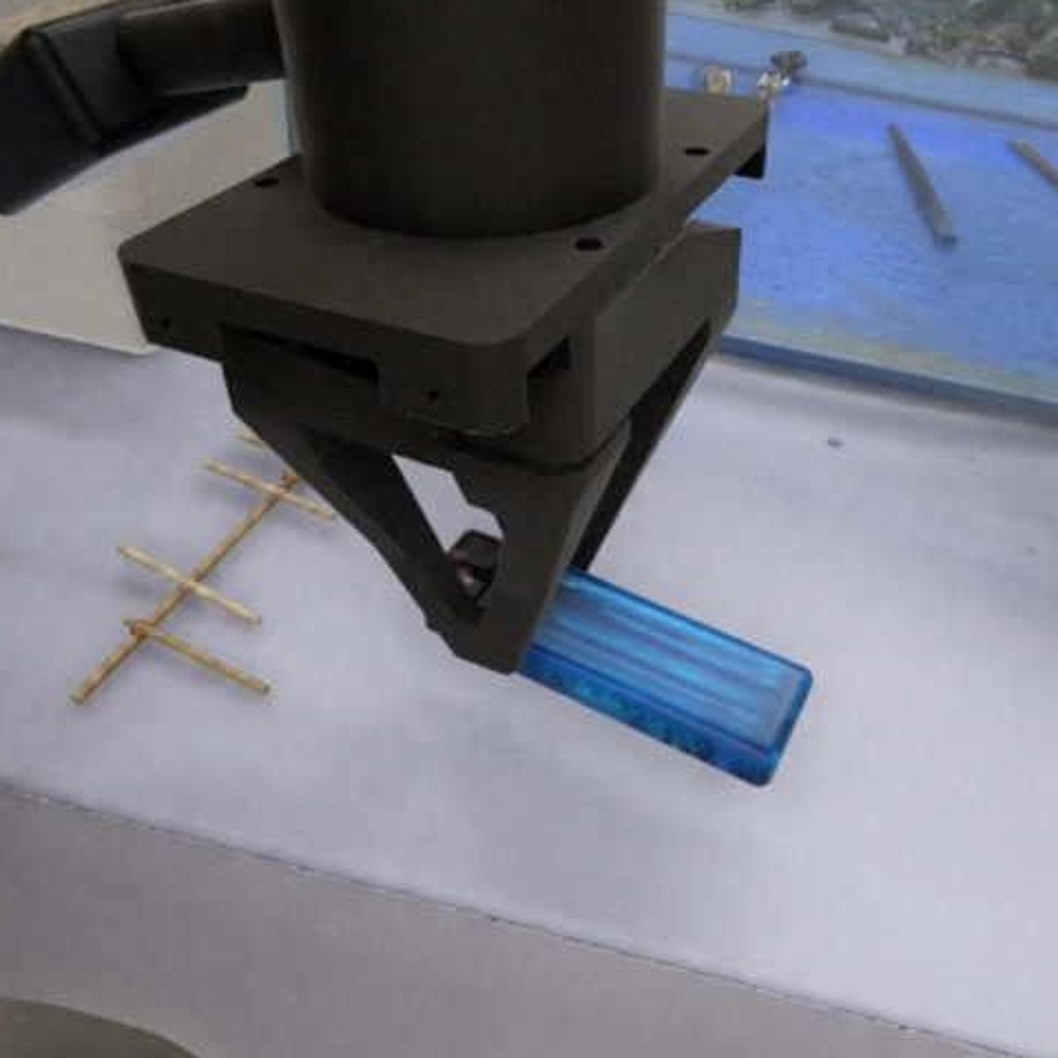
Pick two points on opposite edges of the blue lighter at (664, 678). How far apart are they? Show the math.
True span ~ 2.7 cm
Edges: (640, 732), (692, 619)
Span in pixels = sqrt((692 - 640)**2 + (732 - 619)**2) = 124 px
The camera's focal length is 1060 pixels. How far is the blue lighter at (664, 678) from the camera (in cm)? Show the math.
Distance = focal length * true span / span in pixels = 1060 * 2.7 / 124 = 23.1 cm
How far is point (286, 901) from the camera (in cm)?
23.4
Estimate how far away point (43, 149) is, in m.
0.186
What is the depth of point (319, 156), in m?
0.152
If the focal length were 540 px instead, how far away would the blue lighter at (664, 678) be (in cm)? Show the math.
Distance = focal length * true span / span in pixels = 540 * 2.7 / 124 = 11.8 cm
